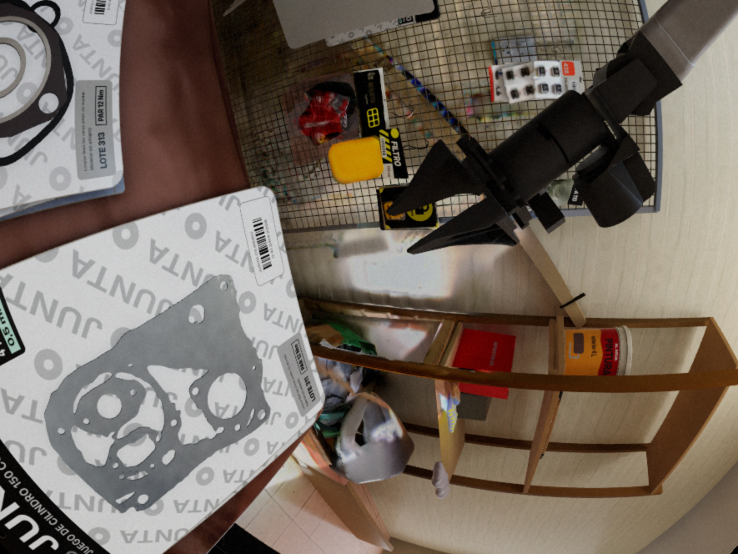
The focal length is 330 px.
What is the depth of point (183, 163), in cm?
20.8
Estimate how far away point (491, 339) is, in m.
1.070
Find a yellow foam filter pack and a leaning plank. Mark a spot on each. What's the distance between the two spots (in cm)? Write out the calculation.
Yellow foam filter pack: pixel (383, 152), depth ≈ 90.5 cm
Leaning plank: pixel (562, 290), depth ≈ 92.2 cm
Offset across the image ≈ 71.0 cm
Depth offset = 92.2 − 90.5 = 1.7 cm
Total distance = √(offset across the image² + depth offset²) = √(71.0² + 1.7²) = 71.0 cm
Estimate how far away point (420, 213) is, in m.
0.938
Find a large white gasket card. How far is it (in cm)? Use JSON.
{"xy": [94, 482], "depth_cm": 11.8}
